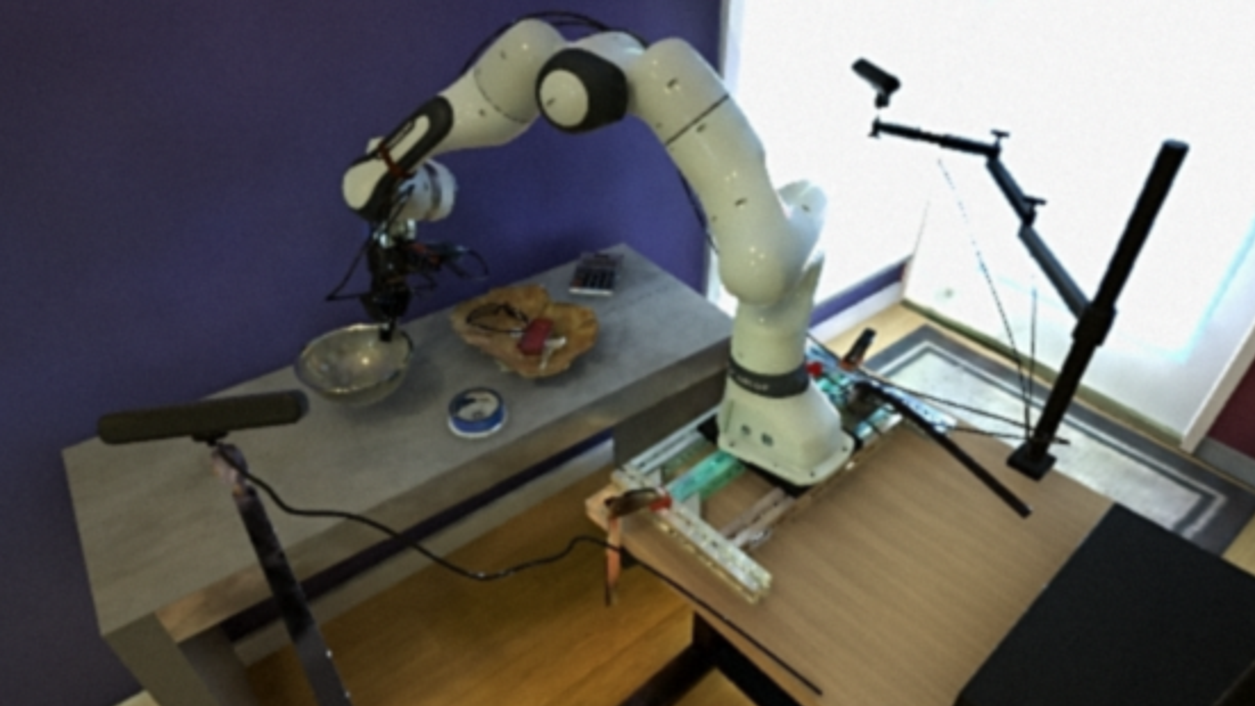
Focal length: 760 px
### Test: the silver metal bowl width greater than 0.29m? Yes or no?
no

